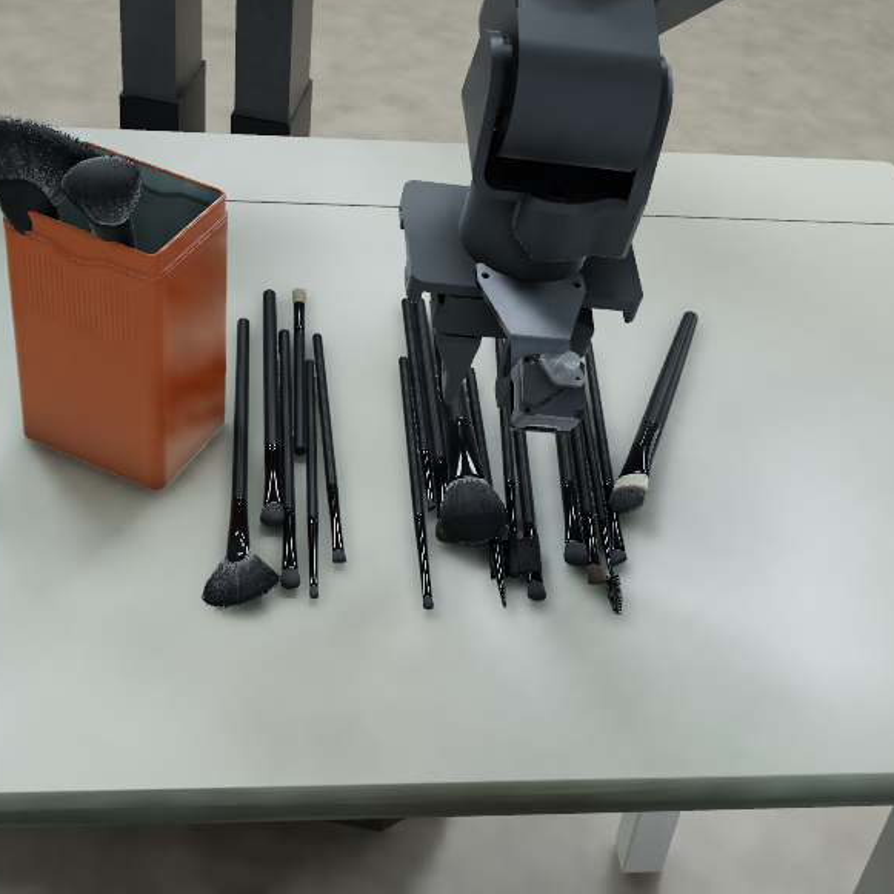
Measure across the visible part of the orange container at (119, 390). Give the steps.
Physical size ≈ 9.9 cm
Edges: (12, 316), (226, 316)
Size in the image = 226 − 12 = 214 px
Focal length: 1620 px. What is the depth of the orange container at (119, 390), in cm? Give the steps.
Depth = focal length × physical size / size in the image = 1620 × 9.9 / 214 = 74.9 cm
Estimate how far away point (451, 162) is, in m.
1.057
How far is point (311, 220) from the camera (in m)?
0.987
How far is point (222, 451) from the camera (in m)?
0.823
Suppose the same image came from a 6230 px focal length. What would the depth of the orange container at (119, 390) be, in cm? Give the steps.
Depth = focal length × physical size / size in the image = 6230 × 9.9 / 214 = 288.2 cm
